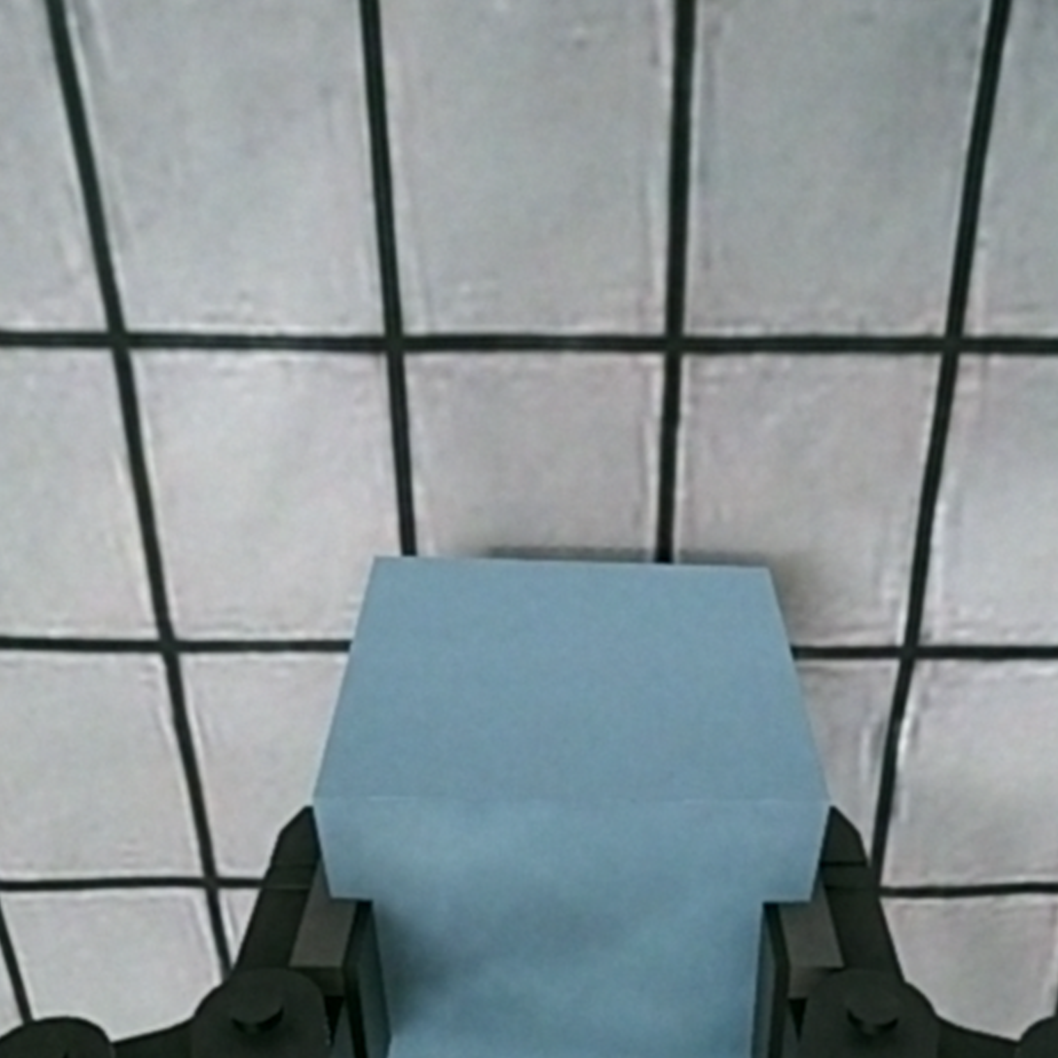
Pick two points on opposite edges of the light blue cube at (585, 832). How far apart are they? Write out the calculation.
Physical span ≈ 5.1 cm
Endpoints: (312, 794), (817, 865)
Apparent span = √((817 - 312)² + (865 - 794)²) = 510 px
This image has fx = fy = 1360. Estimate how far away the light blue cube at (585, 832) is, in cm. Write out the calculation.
Distance from the camera = focal length × physical span / apparent span = 1360 × 5.1 / 510 = 13.6 cm
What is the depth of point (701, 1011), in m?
0.147
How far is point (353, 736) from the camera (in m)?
0.141
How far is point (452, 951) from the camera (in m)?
0.143
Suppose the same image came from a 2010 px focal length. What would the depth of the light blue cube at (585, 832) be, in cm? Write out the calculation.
Distance from the camera = focal length × physical span / apparent span = 2010 × 5.1 / 510 = 20.1 cm
